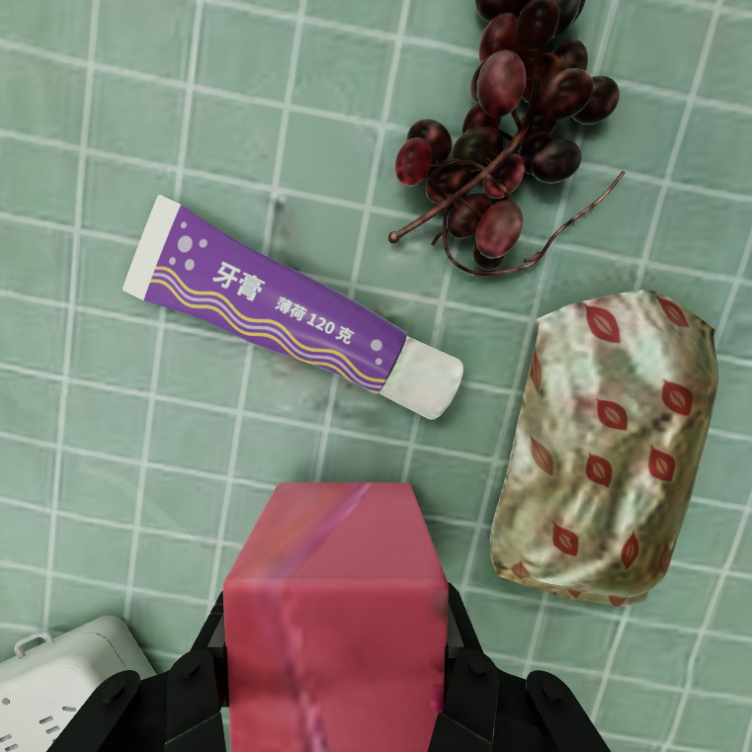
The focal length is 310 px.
With respect to the fingers, the shiny patterned package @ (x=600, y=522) is located on the right.
Right now, the purple toothpaste tube @ (x=348, y=335) is 11.1 cm from the gripper tips.
In camera coordinates, the shiny patterned package has a depth of 14.4 cm.
In the gripper frame, the vertical correction needed to align with the shiny patterned package is 2.4 cm up.
